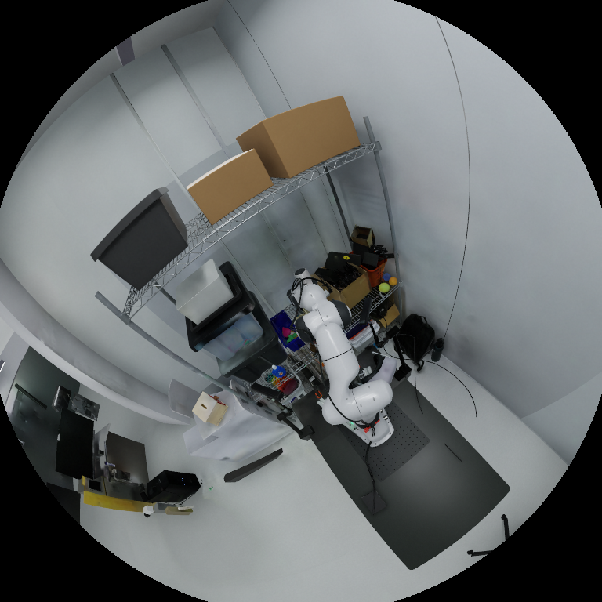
Input: How far do you reckon the dark grey tote @ (161, 243) is from point (234, 114) in inches? Just the number.
Output: 55.2
Input: What's the distance from my viewpoint to the dark grey tote @ (161, 243) in inches? Just the number.
Output: 25.8
Input: Check whether the distance from the camera to point (281, 128) is below 10 in.
Output: No.
Input: depth of the white container @ (198, 303)
Measure in inches. Just the number.
Output: 39.2
